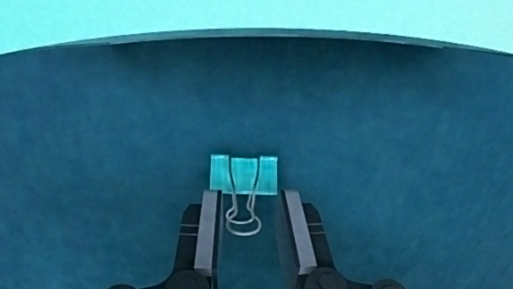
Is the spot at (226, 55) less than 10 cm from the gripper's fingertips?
Yes.
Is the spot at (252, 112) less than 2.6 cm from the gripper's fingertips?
No.
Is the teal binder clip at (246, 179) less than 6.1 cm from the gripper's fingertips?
Yes.
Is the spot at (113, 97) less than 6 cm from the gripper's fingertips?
No.
